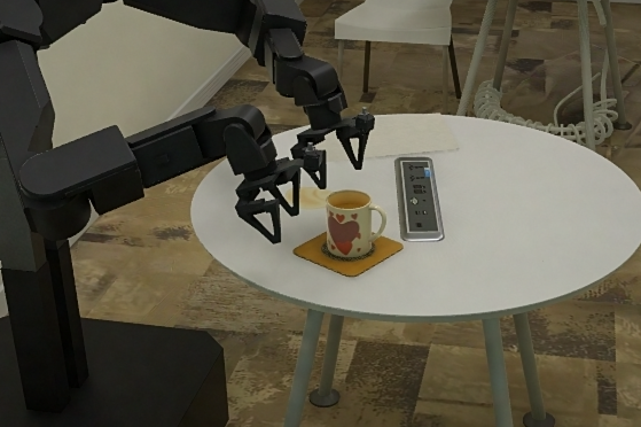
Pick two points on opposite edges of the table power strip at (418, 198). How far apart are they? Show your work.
Actual span ≈ 8.0 cm
Edges: (398, 201), (437, 197)
Span in the image = sqrt((437 - 398)^2 + (201 - 197)^2) = 39 px
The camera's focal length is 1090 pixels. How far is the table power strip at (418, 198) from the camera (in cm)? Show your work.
Distance = focal length * actual span / span in the image = 1090 * 8.0 / 39 = 223.6 cm
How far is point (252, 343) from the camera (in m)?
3.027
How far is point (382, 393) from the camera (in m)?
2.818
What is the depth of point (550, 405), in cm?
276.5
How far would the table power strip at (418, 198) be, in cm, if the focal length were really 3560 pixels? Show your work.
Distance = focal length * actual span / span in the image = 3560 * 8.0 / 39 = 730.3 cm
